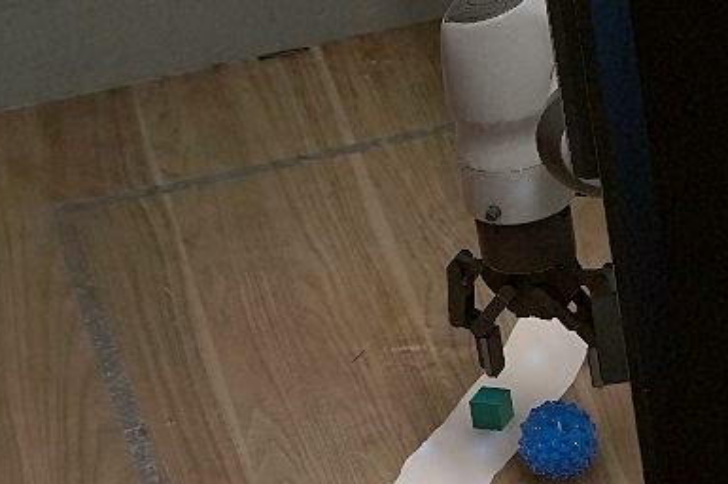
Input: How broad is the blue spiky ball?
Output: around 0.06 m
